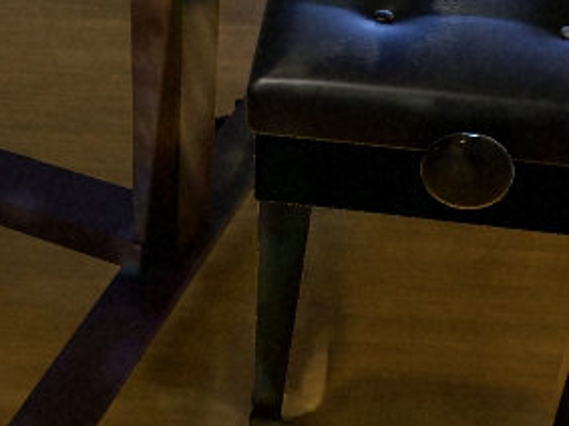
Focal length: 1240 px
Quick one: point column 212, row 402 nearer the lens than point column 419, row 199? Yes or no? No
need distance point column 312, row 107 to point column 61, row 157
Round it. 0.7 m
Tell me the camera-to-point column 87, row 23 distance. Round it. 1.9 m
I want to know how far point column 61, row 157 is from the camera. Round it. 1.6 m
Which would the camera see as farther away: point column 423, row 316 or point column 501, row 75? Point column 423, row 316
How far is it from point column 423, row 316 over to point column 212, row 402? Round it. 0.3 m
